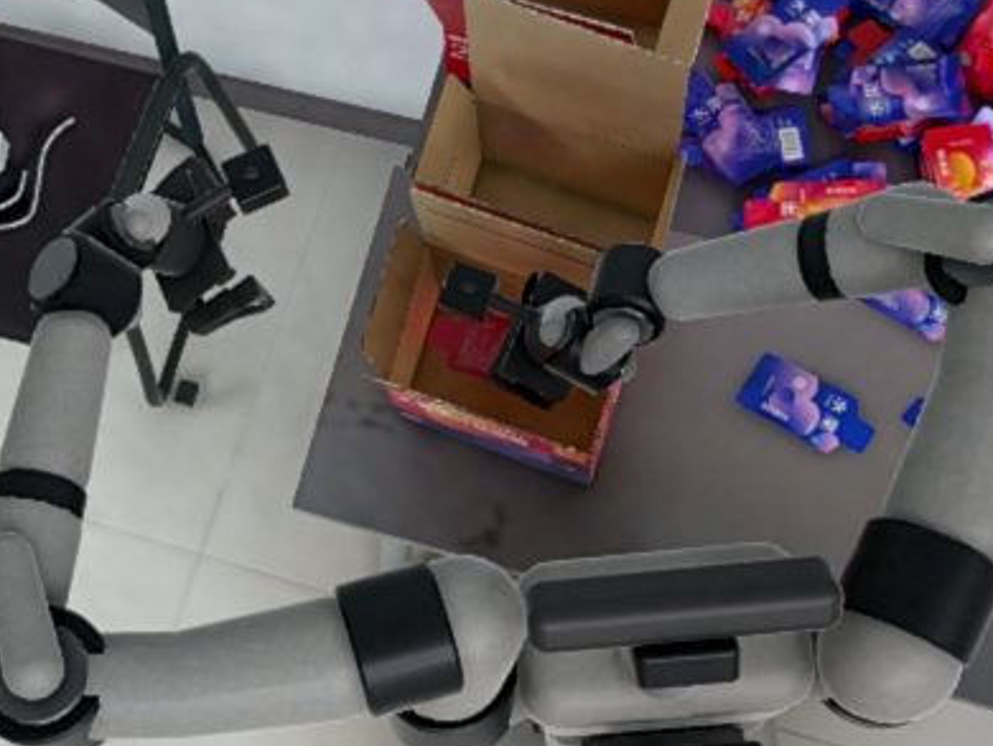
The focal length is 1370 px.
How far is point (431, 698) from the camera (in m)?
0.852
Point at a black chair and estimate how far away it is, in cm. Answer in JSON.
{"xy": [11, 75], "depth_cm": 200.9}
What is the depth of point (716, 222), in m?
1.471
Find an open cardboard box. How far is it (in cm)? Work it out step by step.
Pixel: (589, 156)
Edge pixels: (440, 87), (682, 170)
Size in pixels = √((682 - 440)² + (170 - 87)²) = 256 px
Actual size ≈ 25.0 cm
Depth = focal length × actual size / size in pixels = 1370 × 25.0 / 256 = 133.8 cm
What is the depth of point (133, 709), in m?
0.834
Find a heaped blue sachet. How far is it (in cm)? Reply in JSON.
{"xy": [943, 6], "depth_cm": 145.0}
